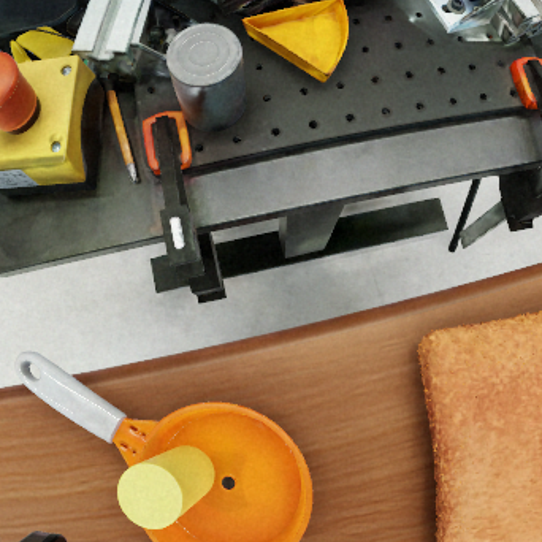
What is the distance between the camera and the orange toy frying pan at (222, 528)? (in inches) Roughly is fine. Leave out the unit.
10

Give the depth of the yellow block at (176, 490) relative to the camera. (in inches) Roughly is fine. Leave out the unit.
8

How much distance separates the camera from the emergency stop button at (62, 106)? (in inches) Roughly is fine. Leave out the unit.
11

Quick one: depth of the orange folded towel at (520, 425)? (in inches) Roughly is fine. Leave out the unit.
10

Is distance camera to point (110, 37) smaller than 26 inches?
Yep.

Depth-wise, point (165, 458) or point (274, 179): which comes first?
point (165, 458)

